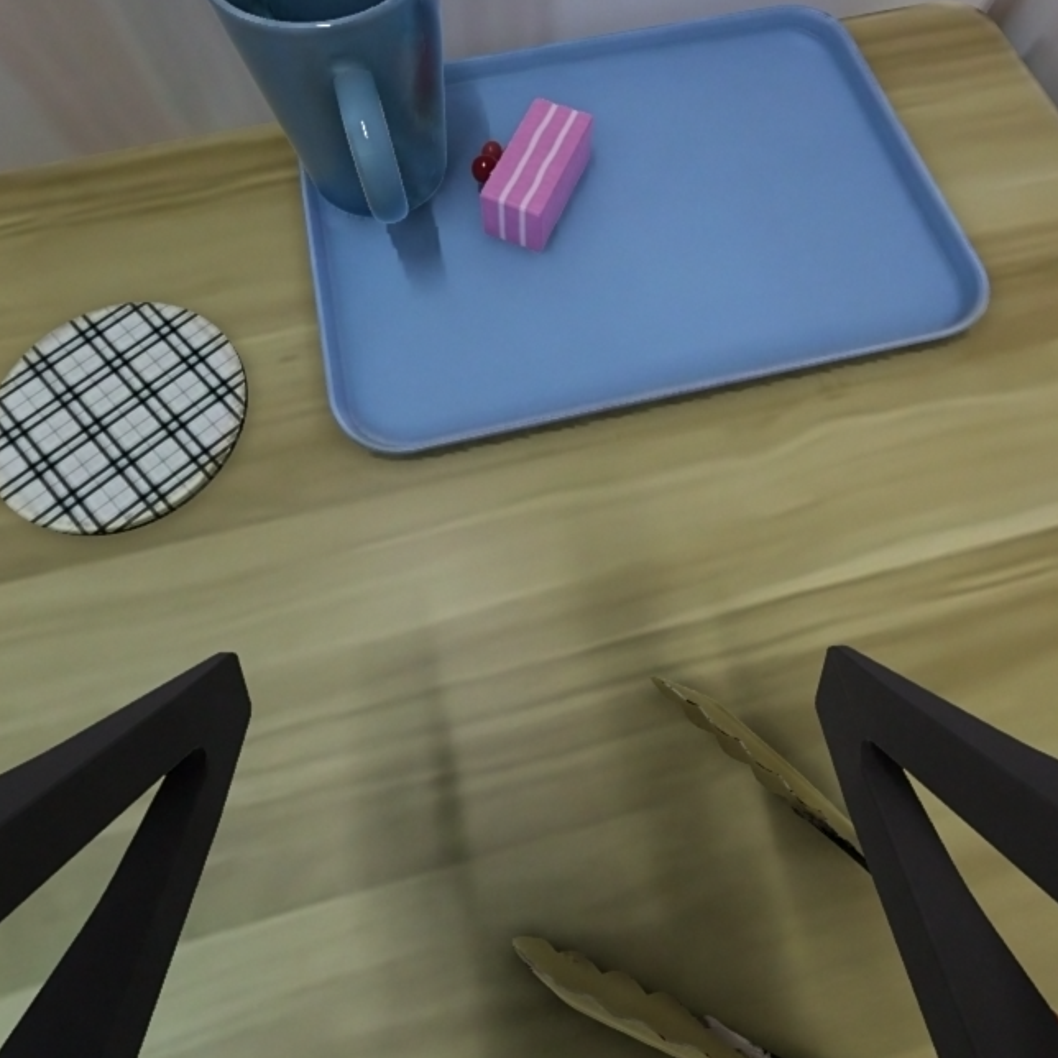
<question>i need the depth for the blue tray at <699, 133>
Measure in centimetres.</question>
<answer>32.5 cm</answer>
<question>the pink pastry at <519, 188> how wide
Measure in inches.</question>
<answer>1.8 in</answer>
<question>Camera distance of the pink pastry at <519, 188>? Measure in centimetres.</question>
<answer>27.9 cm</answer>
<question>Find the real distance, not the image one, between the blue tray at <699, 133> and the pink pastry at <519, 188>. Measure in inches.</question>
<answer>4.5 in</answer>
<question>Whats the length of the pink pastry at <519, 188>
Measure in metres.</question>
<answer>0.069 m</answer>
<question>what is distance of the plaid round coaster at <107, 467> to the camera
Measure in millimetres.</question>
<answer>260 mm</answer>
